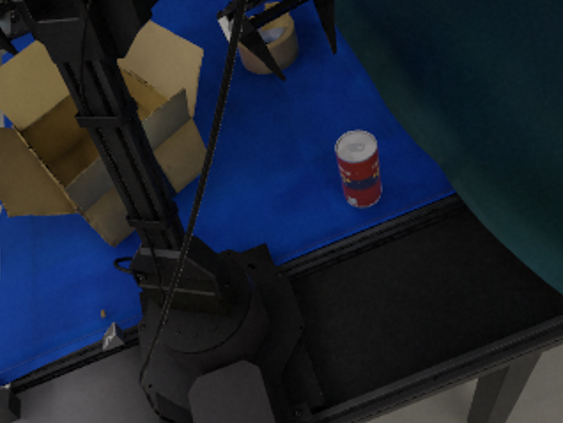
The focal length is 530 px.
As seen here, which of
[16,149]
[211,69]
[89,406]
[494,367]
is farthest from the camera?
[211,69]

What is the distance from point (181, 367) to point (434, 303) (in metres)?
0.314

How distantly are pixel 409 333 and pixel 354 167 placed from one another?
20.9 centimetres

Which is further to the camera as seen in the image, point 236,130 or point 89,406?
point 236,130

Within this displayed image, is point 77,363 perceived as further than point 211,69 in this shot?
No

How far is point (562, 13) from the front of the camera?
45.2 centimetres

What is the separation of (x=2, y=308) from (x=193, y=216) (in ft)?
2.212

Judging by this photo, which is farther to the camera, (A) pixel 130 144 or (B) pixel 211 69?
(B) pixel 211 69

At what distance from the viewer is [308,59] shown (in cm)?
94.2

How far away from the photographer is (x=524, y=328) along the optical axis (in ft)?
2.034

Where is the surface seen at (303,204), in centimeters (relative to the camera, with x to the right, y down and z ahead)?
(3.1, -1.1, 77.1)

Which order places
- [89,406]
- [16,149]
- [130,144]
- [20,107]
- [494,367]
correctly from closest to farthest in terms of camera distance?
[130,144], [494,367], [89,406], [16,149], [20,107]

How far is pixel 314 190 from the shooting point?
781 millimetres

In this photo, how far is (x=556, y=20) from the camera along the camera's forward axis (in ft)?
1.515

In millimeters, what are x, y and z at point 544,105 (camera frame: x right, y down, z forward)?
(250, -102, 524)

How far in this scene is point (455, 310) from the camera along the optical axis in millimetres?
646

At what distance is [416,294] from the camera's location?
0.666 m

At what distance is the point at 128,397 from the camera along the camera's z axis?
0.665 m

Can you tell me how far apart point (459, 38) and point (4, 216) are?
0.766 m

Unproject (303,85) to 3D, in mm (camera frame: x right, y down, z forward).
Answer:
(37, -217, 907)

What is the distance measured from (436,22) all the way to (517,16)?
0.157m

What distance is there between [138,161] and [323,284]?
34.5 centimetres

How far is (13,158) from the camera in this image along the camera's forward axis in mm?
758
